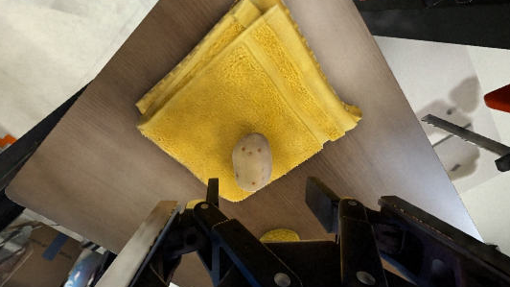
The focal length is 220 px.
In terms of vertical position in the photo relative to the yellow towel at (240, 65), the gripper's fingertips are further down.
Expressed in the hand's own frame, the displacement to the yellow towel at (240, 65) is 1.2 cm left, 9.3 cm up and 5.0 cm forward.
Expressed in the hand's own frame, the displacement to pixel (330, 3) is 6.8 cm right, 14.8 cm up and 5.5 cm forward.
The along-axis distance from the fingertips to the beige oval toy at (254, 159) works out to 3.2 cm.
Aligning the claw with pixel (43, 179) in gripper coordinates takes 25.4 cm left and 4.1 cm down.
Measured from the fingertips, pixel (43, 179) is 27.9 cm away.
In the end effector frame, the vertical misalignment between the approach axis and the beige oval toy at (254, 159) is 1.0 cm up.
